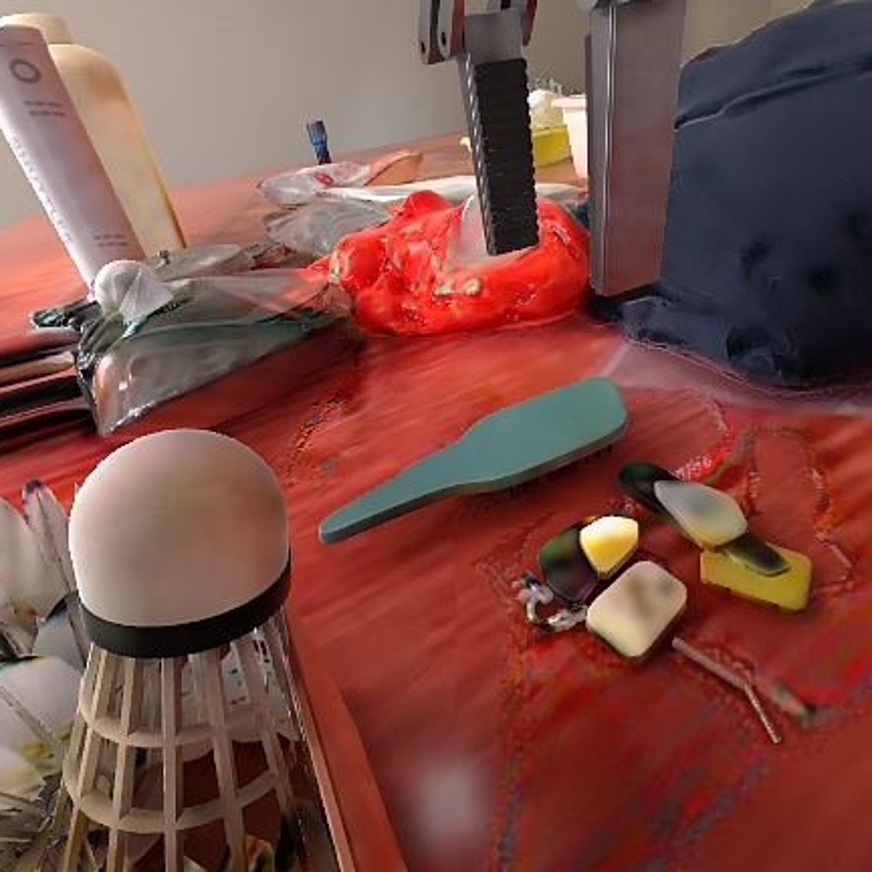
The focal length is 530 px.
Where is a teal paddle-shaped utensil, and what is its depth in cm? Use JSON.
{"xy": [582, 422], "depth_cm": 21.4}
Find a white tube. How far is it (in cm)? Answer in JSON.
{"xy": [53, 138], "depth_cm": 50.3}
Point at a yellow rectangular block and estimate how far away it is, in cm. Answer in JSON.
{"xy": [729, 560], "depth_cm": 16.5}
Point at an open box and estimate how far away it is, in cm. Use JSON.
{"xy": [313, 711], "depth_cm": 7.5}
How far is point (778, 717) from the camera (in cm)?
12.8
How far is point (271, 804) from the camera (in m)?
0.13
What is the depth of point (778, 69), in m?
0.33
